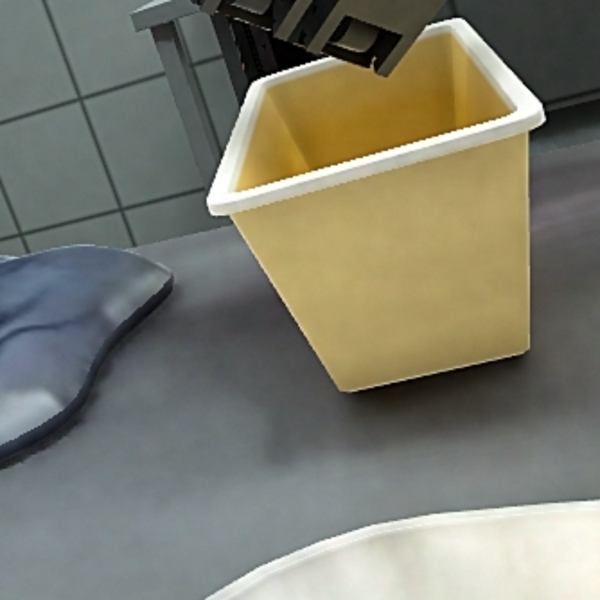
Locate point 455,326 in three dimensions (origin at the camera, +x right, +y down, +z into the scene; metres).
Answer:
(0.034, 0.005, 0.230)

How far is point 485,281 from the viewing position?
223 mm

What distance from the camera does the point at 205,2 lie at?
25.7 cm

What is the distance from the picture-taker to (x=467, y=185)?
0.686 ft

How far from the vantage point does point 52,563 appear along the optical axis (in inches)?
8.26

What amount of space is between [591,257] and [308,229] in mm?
94

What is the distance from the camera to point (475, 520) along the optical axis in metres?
0.100

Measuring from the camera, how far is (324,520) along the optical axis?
19.9 centimetres

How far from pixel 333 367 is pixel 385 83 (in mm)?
128

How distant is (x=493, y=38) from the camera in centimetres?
217.1

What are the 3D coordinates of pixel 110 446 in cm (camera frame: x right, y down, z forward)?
(-4.8, 3.7, 25.0)

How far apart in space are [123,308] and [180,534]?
0.121m

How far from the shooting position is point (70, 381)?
10.71 inches
